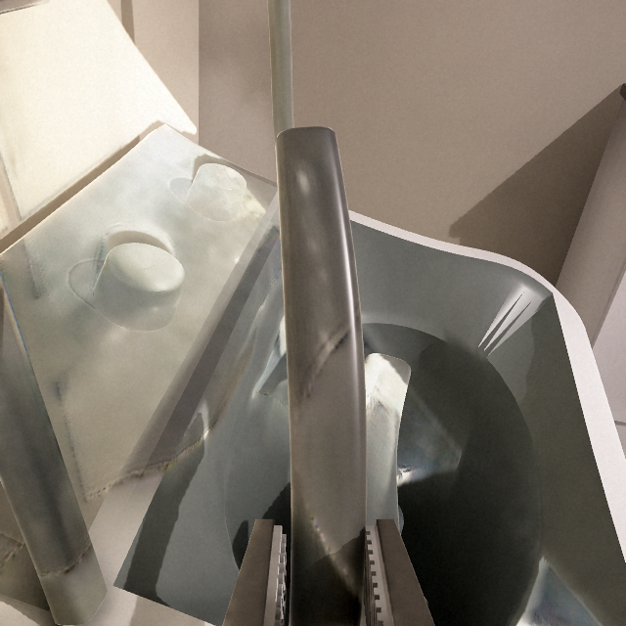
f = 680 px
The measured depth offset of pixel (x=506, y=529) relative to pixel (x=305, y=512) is 20 in.
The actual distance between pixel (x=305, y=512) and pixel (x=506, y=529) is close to 23 in.
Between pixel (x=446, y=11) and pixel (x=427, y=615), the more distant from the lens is pixel (x=446, y=11).
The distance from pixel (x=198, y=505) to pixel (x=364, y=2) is 65 in.
